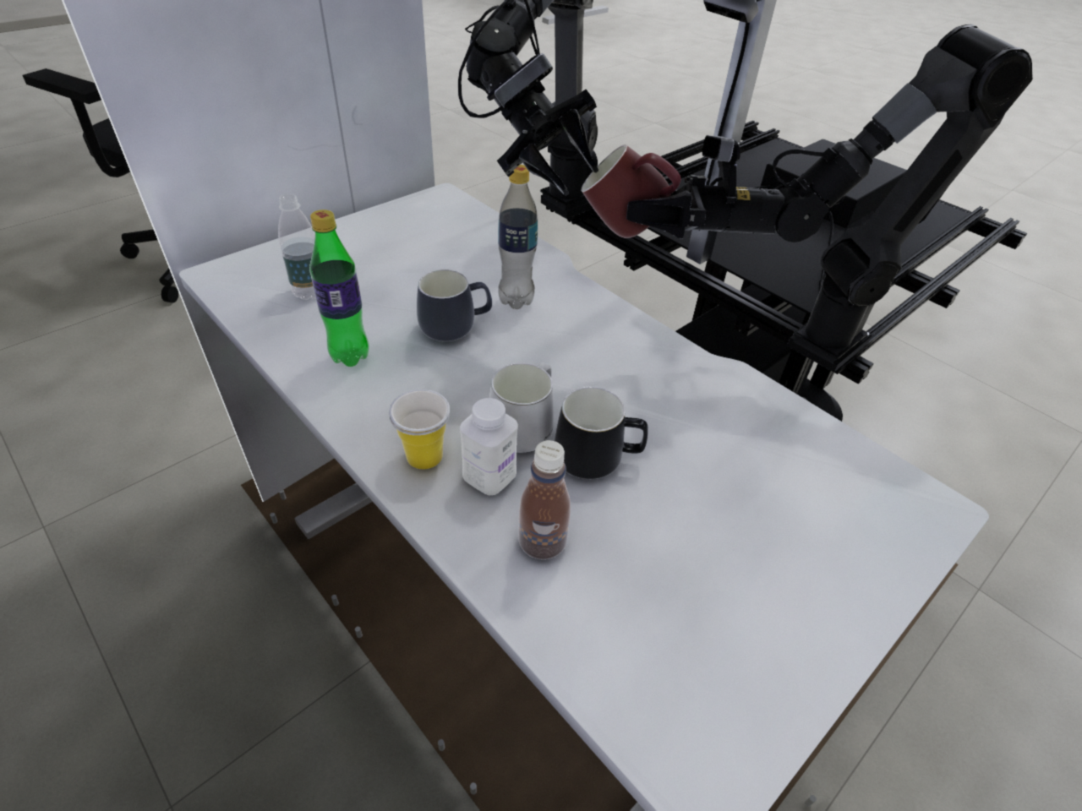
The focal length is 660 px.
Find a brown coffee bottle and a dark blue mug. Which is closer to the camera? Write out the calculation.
Brown coffee bottle: pixel (551, 496), depth ≈ 71.1 cm
Dark blue mug: pixel (437, 289), depth ≈ 108.8 cm
Compare the depths: 71.1 < 108.8
Answer: brown coffee bottle
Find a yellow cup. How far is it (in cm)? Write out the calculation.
Location: (416, 410)
Edges: (388, 410), (449, 410)
Size in the image = 449 − 388 = 61 px
Actual size ≈ 7.5 cm
Depth = focal length × actual size / size in the image = 660 × 7.5 / 61 = 81.1 cm
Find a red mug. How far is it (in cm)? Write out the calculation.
Location: (625, 166)
Edges: (602, 221), (656, 154)
Size in the image = √((656 − 602)² + (221 − 154)²) = 86 px
Actual size ≈ 10.6 cm
Depth = focal length × actual size / size in the image = 660 × 10.6 / 86 = 81.3 cm
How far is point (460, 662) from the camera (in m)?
1.403
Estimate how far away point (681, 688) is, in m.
0.681
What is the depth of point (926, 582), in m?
0.785
